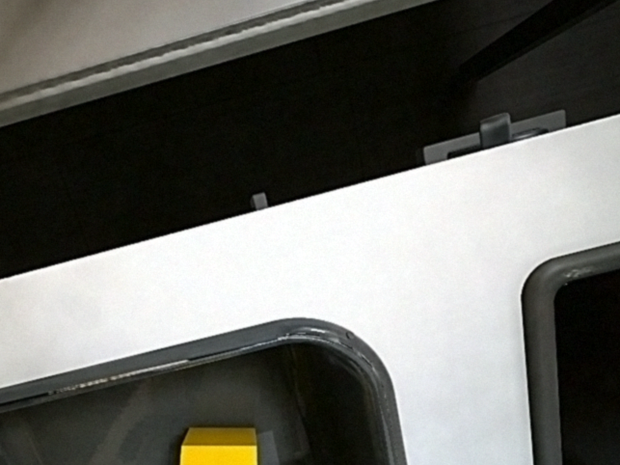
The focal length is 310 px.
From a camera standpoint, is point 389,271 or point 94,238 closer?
point 389,271

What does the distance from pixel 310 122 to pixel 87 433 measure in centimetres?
63.0

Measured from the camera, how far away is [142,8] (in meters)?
0.196

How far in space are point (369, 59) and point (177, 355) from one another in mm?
709

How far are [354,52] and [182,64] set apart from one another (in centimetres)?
53.6

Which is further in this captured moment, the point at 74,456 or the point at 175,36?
the point at 175,36

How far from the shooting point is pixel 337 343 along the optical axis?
0.108m

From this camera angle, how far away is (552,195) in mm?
129

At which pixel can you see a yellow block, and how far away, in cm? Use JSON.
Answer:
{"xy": [228, 451], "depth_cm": 13.9}

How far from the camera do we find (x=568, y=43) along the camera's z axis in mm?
781

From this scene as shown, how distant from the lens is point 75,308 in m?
0.091

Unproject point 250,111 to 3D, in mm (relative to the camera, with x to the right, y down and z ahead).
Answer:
(-138, -226, 641)

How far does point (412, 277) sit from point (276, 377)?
104 millimetres

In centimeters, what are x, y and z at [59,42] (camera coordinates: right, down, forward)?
(-16.2, -11.7, 18.4)

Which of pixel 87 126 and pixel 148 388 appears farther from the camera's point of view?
pixel 87 126

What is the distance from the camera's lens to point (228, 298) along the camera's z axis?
0.340 feet

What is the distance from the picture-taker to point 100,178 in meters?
0.572

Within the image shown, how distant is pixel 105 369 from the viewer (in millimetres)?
90
